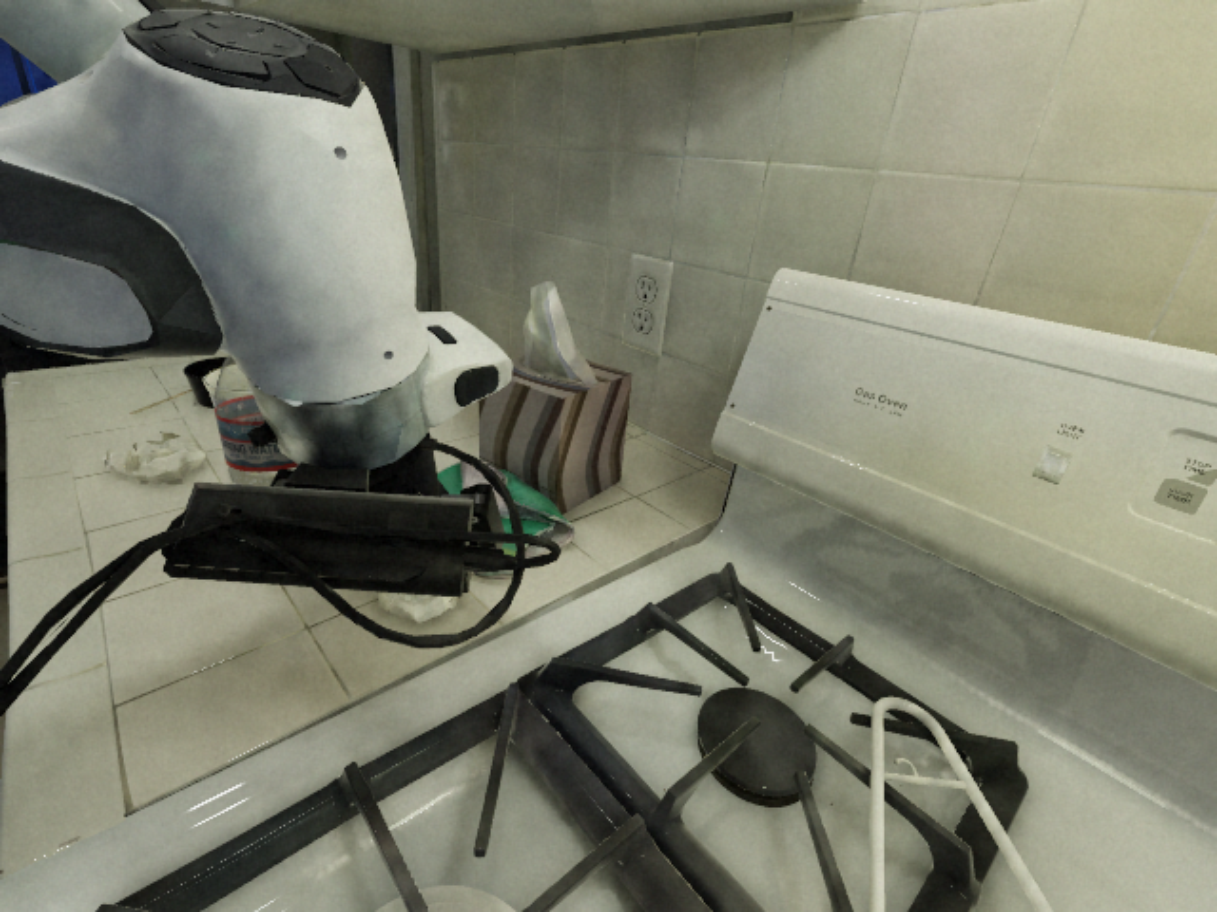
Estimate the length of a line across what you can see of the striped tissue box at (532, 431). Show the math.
Real size ≈ 15.4 cm
Endpoints: (479, 426), (625, 442)
Size in pixels = √((625 − 479)² + (442 − 426)²) = 147 px
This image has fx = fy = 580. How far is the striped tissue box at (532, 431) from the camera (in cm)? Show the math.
Distance from the camera = focal length × real size ÷ size in pixels = 580 × 15.4 ÷ 147 = 60.8 cm
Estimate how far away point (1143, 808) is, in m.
0.366
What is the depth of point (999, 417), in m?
0.375
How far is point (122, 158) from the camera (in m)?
0.196
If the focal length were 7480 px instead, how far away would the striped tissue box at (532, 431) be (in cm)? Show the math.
Distance from the camera = focal length × real size ÷ size in pixels = 7480 × 15.4 ÷ 147 = 783.6 cm
